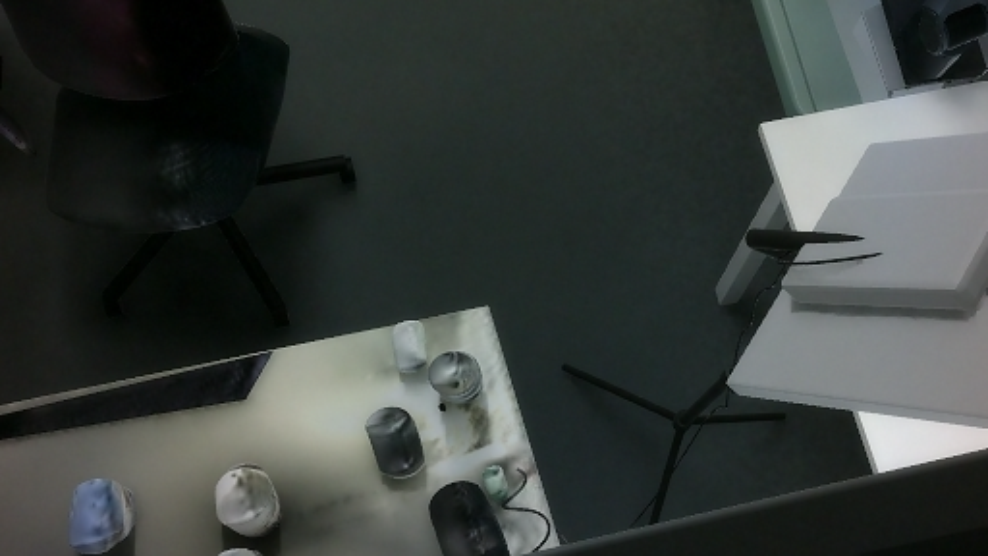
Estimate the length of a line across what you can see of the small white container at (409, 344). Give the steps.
Actual size ~ 8.0 cm
Edges: (409, 320), (409, 372)
Size in the image = 372 - 320 = 52 px
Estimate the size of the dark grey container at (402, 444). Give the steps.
Actual size ~ 10.8 cm
Edges: (383, 407), (407, 476)
Size in the image = sqrt((407 - 383)**2 + (476 - 407)**2) = 73 px
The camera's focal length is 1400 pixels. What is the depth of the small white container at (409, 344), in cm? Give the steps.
Distance from the camera = focal length * actual size / size in the image = 1400 * 8.0 / 52 = 215.4 cm
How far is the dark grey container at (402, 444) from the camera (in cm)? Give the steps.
Distance from the camera = focal length * actual size / size in the image = 1400 * 10.8 / 73 = 207.1 cm
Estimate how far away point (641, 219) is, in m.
2.970
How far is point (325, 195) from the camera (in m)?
2.971
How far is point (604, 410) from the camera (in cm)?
283.6
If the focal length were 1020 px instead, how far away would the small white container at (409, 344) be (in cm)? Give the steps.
Distance from the camera = focal length * actual size / size in the image = 1020 * 8.0 / 52 = 156.9 cm
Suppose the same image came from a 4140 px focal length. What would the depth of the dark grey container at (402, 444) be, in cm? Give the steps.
Distance from the camera = focal length * actual size / size in the image = 4140 * 10.8 / 73 = 612.5 cm
